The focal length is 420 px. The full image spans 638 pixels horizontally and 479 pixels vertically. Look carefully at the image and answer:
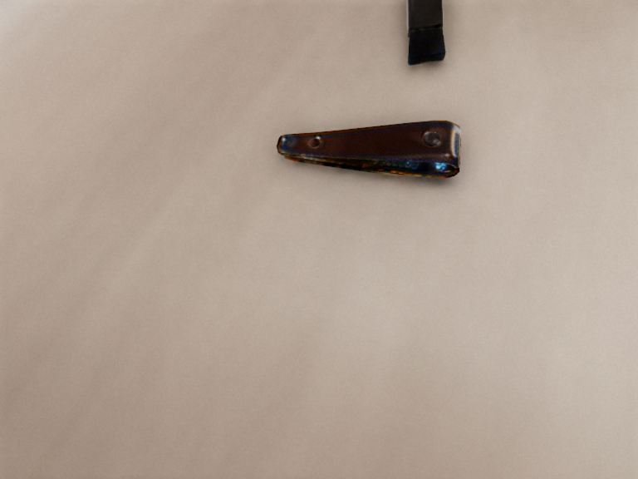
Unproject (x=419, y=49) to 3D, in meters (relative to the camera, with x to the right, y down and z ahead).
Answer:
(0.032, -0.061, 0.134)

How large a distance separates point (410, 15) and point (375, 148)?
0.061m

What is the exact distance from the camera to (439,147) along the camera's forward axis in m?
0.107

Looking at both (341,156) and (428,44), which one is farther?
(428,44)

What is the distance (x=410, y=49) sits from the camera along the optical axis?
135mm

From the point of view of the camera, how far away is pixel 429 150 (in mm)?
107

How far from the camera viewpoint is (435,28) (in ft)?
0.452

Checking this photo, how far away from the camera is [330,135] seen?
0.389ft

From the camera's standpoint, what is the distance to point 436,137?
108mm

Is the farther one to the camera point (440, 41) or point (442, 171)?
point (440, 41)

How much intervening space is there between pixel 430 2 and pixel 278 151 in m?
0.078

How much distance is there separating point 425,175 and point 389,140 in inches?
0.53

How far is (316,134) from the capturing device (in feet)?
0.393

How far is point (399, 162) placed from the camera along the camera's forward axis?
0.374 feet

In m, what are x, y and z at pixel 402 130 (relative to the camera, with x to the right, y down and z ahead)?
(0.022, -0.029, 0.113)
